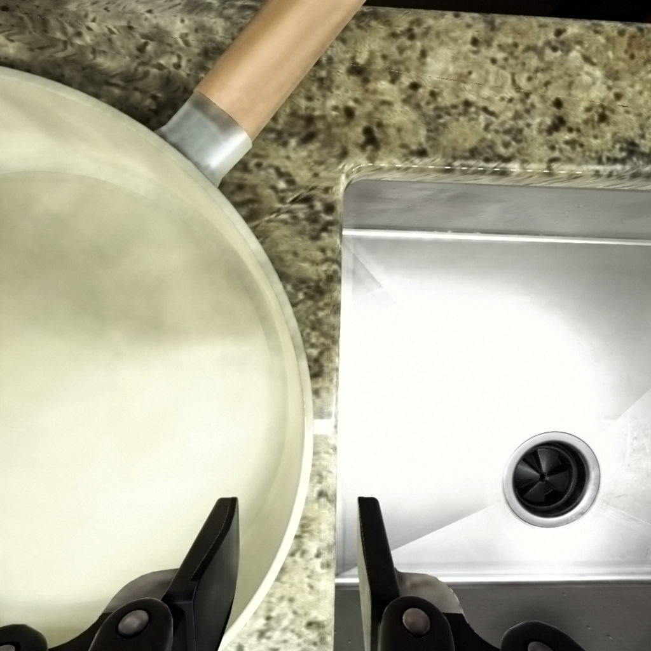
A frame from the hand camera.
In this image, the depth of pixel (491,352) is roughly 36.2 centimeters.
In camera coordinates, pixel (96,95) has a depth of 18.0 centimeters.
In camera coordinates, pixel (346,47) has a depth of 18.3 centimeters.
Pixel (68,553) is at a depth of 19.1 centimeters.
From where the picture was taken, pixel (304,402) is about 13.9 centimeters away.
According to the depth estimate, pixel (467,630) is 6.2 centimeters from the camera.
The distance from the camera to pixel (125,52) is 17.9 centimeters.
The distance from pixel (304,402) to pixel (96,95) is 19.9 centimeters.
